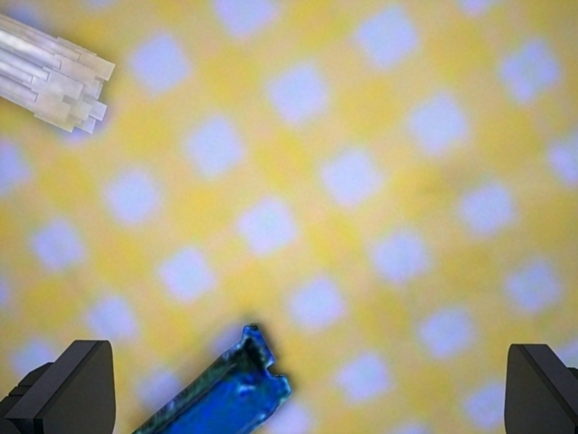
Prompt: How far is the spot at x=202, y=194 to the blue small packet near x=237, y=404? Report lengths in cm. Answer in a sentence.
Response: The distance is about 12.0 cm.

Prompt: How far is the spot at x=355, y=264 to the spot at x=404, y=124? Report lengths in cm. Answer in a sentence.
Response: The distance is about 8.2 cm.

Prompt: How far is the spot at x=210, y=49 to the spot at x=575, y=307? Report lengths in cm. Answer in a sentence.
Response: The distance is about 24.8 cm.

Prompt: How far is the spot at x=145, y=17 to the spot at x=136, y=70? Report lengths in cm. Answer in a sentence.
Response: The distance is about 2.8 cm.

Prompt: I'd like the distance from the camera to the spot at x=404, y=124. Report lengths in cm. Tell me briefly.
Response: Around 36.2 cm.

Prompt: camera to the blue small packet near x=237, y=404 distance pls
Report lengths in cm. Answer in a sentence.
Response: That's 37.9 cm.

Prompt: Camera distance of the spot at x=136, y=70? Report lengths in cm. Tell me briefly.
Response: About 36.1 cm.

